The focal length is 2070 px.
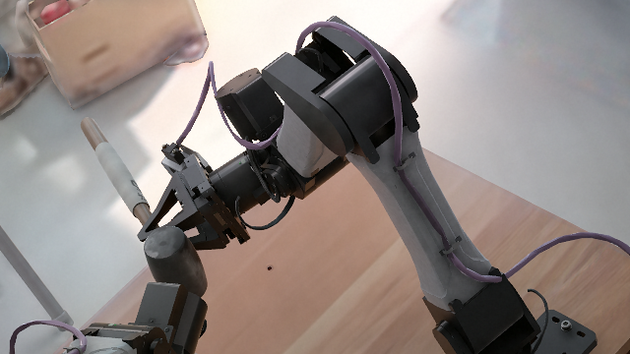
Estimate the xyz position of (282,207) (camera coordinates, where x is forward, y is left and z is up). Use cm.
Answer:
(244.4, 3.9, -3.7)

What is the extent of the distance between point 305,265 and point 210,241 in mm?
157

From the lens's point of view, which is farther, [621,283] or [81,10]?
[81,10]

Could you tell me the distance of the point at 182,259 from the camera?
2.196 m

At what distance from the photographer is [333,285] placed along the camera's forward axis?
2339 millimetres

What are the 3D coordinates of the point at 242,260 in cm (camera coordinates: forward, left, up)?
(240.4, 8.4, -9.6)

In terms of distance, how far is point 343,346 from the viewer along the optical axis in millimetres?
2274

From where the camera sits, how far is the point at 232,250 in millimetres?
2419

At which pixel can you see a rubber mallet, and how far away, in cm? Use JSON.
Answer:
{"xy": [164, 251], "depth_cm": 219.3}

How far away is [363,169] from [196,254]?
0.321 metres

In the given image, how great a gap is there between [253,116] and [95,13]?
1.547 metres

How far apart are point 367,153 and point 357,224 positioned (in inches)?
18.44

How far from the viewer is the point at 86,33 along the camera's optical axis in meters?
3.706

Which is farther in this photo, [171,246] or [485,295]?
[171,246]

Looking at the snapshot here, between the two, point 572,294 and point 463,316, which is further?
point 572,294

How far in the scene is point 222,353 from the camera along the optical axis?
2.315 meters

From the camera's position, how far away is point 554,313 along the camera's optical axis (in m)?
2.172

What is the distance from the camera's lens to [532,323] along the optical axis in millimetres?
2068
